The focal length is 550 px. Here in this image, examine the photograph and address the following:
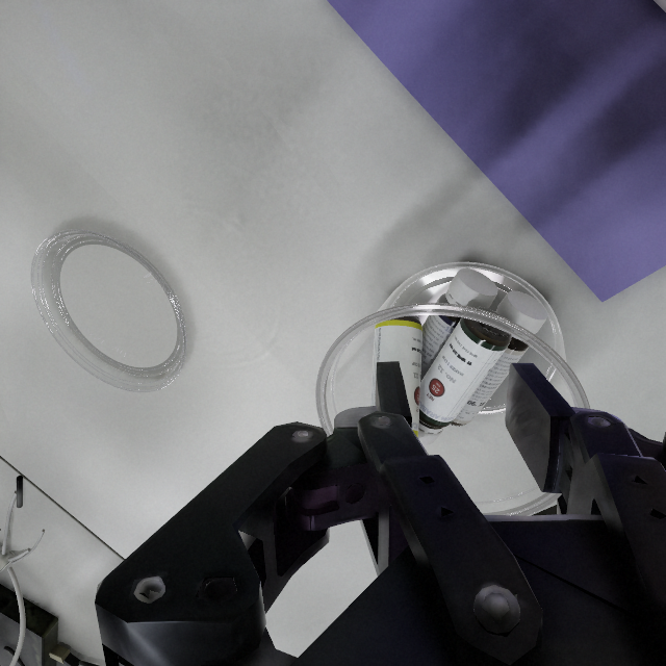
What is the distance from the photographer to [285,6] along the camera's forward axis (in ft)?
0.793

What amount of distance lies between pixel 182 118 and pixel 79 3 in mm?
73

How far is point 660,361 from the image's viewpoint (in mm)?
262

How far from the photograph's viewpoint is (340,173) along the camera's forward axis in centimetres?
27.1

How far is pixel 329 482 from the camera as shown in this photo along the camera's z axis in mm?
117

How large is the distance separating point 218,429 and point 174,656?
0.335 m

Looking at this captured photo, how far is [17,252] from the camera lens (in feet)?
1.256

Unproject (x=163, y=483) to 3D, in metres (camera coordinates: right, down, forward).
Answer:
(-0.143, 0.127, 0.462)

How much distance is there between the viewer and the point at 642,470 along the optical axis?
0.315ft

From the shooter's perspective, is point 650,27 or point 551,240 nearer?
point 650,27

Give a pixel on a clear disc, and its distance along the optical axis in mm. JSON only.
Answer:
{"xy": [148, 352], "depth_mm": 383}

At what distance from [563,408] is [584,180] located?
5.42 inches

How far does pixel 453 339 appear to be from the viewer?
0.251 m

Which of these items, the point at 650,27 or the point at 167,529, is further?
the point at 650,27

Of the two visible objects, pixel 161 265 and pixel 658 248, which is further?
pixel 161 265

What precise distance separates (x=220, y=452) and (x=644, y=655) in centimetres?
37.1

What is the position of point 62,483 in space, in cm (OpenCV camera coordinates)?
(-25.8, 14.4, 52.2)

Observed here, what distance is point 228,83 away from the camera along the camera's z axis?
26.8 cm
